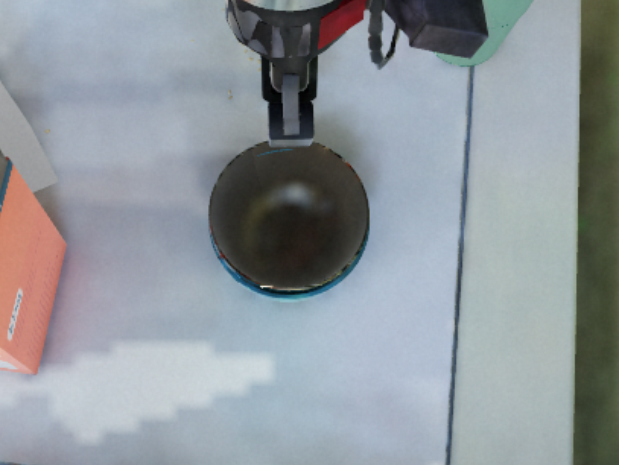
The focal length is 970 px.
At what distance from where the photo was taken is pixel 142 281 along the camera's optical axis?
74.4 centimetres

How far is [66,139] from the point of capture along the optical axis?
2.549 ft

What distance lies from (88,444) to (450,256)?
30.8 cm

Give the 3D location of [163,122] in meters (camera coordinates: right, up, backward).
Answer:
(-0.119, 0.090, -0.785)

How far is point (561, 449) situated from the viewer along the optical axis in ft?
2.374

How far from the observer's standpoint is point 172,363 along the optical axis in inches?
28.60

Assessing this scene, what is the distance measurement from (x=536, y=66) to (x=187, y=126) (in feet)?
0.980

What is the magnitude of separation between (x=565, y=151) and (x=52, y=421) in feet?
1.493

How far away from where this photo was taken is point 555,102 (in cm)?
81.0

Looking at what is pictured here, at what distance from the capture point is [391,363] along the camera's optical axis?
734mm

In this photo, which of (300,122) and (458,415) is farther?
(458,415)

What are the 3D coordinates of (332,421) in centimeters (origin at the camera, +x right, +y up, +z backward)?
(1.7, -13.9, -72.0)

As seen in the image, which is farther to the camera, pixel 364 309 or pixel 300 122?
pixel 364 309

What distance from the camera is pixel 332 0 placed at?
1.634ft

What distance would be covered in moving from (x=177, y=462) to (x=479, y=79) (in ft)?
1.294

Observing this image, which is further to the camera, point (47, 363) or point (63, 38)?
point (63, 38)

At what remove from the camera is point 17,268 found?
24.88 inches

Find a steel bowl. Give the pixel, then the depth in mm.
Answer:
(303, 236), 752 mm
